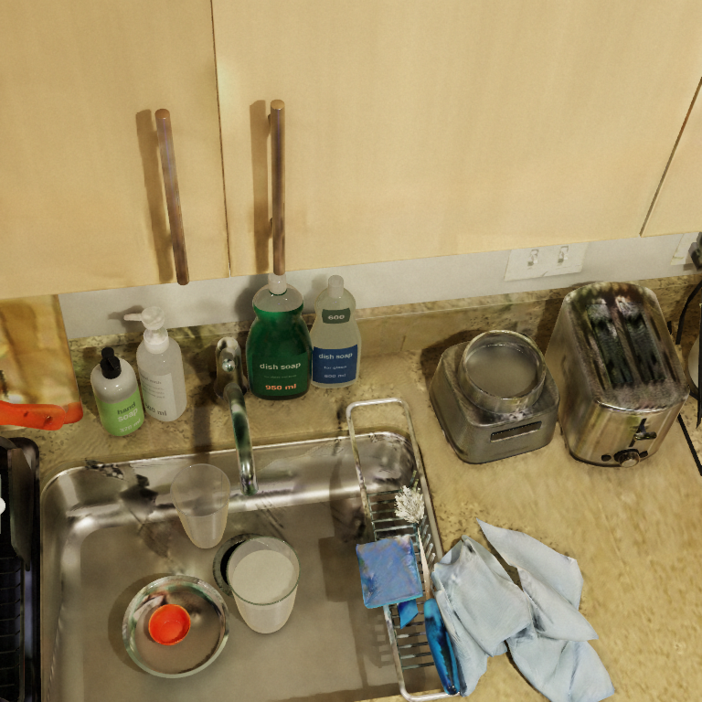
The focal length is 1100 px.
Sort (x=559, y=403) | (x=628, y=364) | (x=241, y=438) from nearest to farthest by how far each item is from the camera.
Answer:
(x=241, y=438), (x=628, y=364), (x=559, y=403)

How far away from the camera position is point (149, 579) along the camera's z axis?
1690 mm

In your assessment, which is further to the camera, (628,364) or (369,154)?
(628,364)

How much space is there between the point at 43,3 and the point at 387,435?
1.028 metres

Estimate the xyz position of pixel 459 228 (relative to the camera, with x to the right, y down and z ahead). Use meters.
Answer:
(0.105, -0.119, 1.065)

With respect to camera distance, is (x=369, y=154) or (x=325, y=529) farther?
(x=325, y=529)

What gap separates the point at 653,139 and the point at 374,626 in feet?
3.047

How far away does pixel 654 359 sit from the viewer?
1.568 m

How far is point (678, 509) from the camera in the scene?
5.318 feet

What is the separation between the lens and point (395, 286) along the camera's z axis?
5.418 ft

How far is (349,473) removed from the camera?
5.817ft

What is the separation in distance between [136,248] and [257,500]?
2.719 feet

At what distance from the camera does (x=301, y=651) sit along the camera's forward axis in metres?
1.636

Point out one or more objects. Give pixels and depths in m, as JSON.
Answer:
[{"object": "blue sponge cloth", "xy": [398, 577], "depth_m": 1.511}, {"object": "green dish soap bottle", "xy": [266, 359], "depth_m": 1.598}, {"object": "silver toaster", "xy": [633, 346], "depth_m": 1.579}, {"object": "light blue cloth", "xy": [496, 607], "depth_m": 1.459}, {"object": "drinking glass", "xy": [207, 526], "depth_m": 1.625}]

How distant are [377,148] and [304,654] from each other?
3.040 feet

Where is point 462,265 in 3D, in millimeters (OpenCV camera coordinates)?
(165, -127, 1636)

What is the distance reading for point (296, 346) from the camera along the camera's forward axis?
1584 mm

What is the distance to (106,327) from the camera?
1.618m
